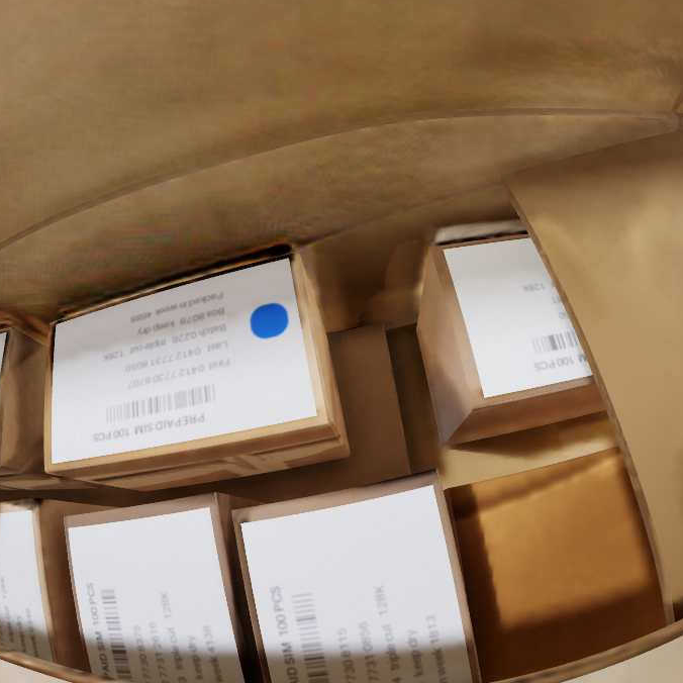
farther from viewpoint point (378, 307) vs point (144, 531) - point (378, 307)
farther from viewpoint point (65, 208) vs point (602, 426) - point (602, 426)
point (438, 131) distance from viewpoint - 94mm
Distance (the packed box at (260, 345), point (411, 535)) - 58mm
